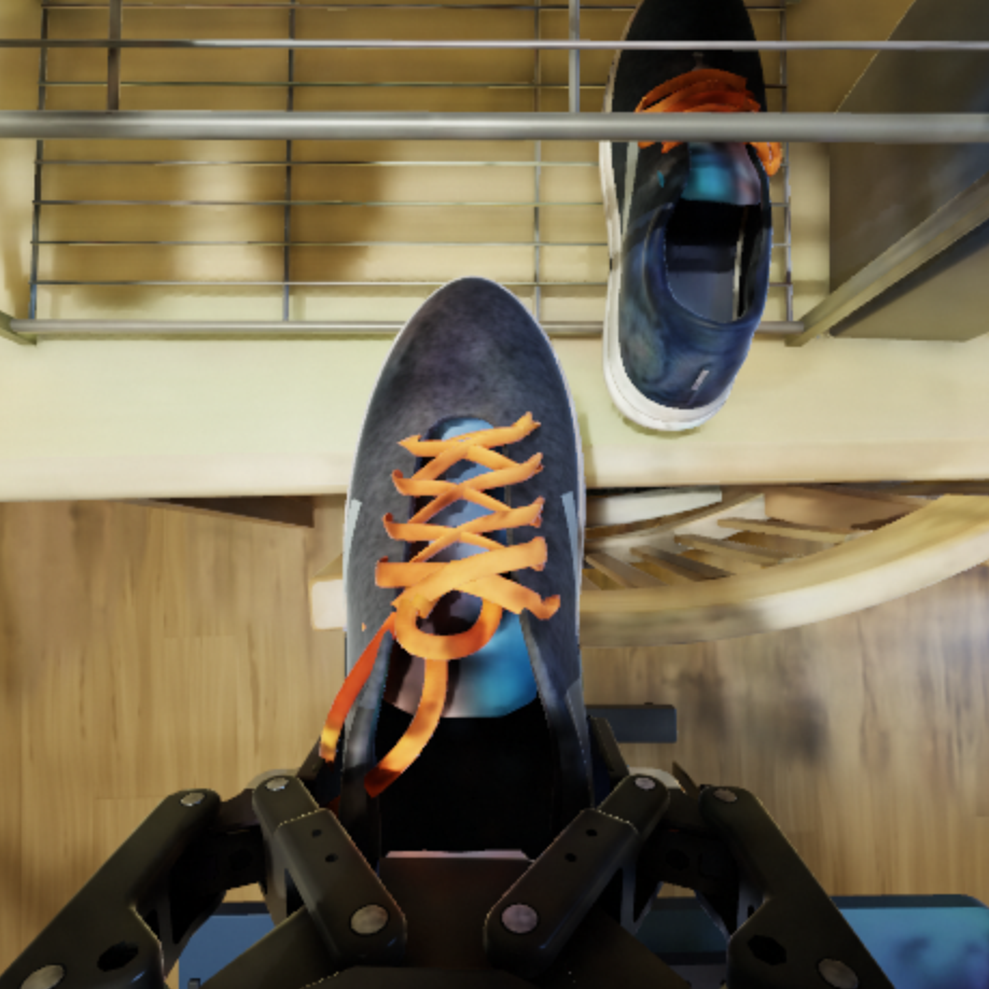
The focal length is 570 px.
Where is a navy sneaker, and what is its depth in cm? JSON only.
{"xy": [673, 203], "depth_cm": 32.0}
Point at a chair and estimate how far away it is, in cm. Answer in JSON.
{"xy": [809, 589], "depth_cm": 34.6}
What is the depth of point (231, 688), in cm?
119.3
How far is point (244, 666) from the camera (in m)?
1.195
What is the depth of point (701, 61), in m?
0.360
